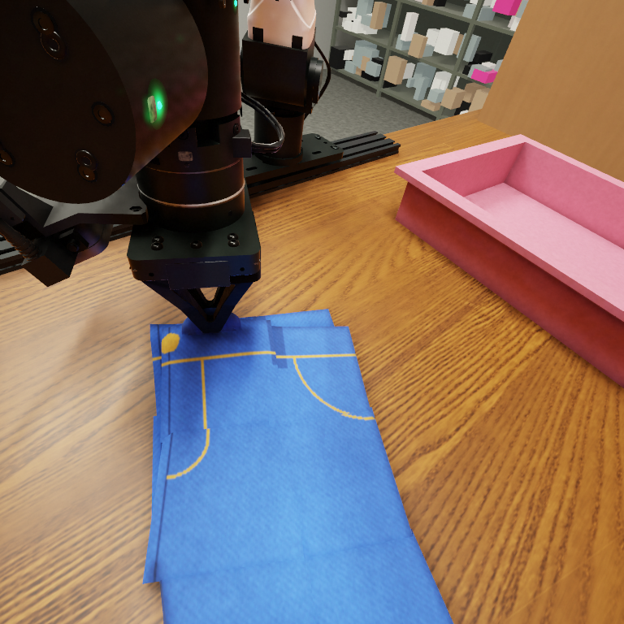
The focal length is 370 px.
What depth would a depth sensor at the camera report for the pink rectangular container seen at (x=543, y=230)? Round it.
52 cm

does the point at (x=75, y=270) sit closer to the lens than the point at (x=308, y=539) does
nope

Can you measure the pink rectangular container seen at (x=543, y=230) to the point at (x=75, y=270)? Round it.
58 cm

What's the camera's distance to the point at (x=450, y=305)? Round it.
39 cm

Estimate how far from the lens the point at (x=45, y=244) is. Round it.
19 cm

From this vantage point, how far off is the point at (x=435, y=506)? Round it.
25 cm

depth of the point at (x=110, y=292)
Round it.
34 cm

